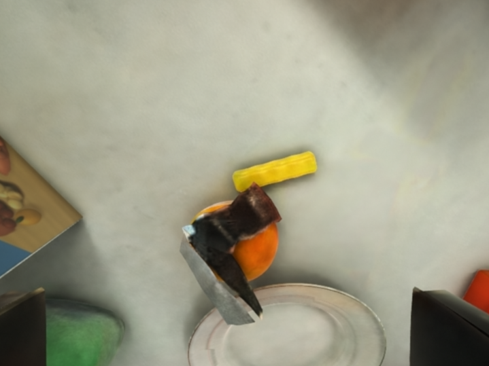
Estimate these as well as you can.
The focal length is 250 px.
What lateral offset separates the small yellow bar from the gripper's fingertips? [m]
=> It's 0.027 metres right.
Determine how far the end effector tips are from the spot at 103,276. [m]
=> About 0.170 metres straight-line.
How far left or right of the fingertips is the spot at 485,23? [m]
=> My estimate is 0.137 metres right.
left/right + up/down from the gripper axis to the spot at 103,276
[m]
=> The gripper should go 0.108 metres left and 0.044 metres down.
